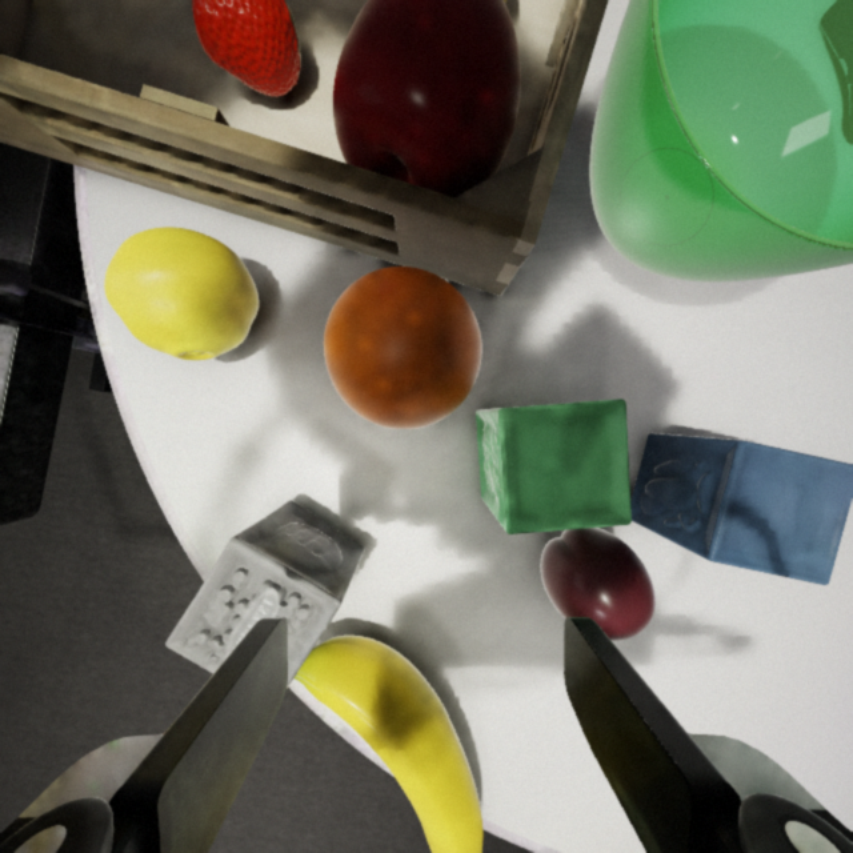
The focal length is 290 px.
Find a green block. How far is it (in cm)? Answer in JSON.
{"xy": [584, 483], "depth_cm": 12.4}
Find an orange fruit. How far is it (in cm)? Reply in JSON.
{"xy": [401, 339], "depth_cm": 10.1}
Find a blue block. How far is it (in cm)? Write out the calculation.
Position in the image: (797, 496)
Edge pixels: (727, 565), (753, 442)
Size in pixels = sqrt((753 - 727)^2 + (565 - 442)^2) = 126 px
Physical size ≈ 5.4 cm
Depth = focal length * physical size / size in pixels = 290 * 5.4 / 126 = 12.4 cm
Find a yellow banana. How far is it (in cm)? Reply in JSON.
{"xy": [408, 725], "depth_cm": 14.4}
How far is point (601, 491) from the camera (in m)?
0.124
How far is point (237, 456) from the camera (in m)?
0.173
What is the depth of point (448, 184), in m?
0.117
